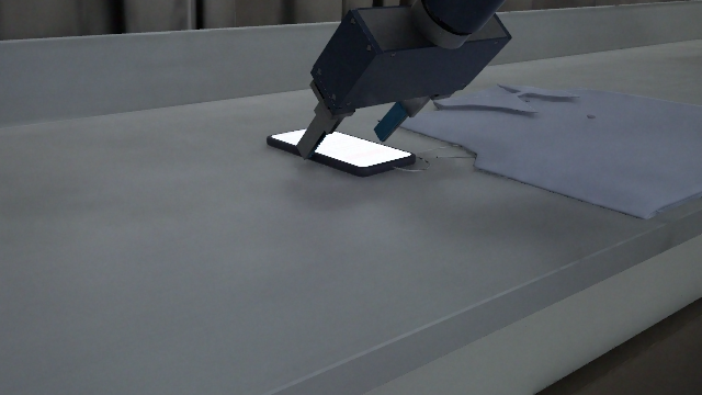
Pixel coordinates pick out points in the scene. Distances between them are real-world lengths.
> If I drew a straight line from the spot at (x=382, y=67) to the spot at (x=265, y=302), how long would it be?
21.5 cm or so.
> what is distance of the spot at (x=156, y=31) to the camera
It's about 86.1 cm away.
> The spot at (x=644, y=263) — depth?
It's roughly 54.0 cm from the lens.
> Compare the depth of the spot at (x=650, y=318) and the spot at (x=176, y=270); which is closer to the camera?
The spot at (x=176, y=270) is the nearer one.
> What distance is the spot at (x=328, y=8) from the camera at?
The spot at (x=328, y=8) sits about 101.5 cm away.
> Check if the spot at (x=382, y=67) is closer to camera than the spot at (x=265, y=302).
Nope
